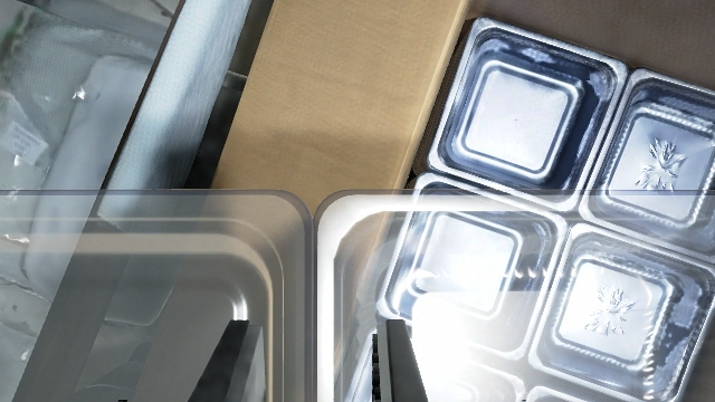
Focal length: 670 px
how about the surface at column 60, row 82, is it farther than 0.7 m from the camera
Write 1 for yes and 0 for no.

1

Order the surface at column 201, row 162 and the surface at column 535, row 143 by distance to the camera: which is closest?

The surface at column 535, row 143

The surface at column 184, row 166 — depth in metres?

0.562 m

